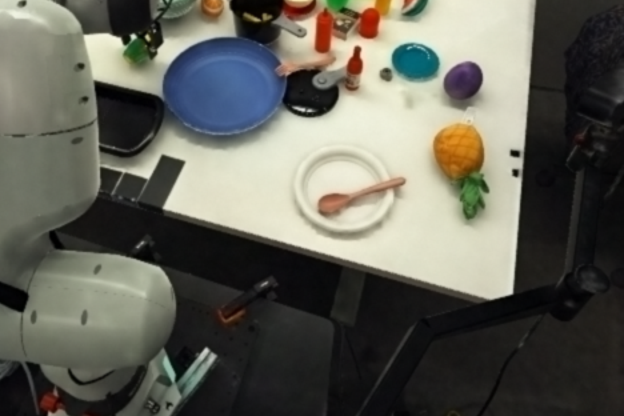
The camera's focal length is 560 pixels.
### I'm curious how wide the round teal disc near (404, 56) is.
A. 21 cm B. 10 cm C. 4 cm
B. 10 cm

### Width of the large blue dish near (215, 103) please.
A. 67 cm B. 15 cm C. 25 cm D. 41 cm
C. 25 cm

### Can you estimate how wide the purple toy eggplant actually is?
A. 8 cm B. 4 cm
A. 8 cm

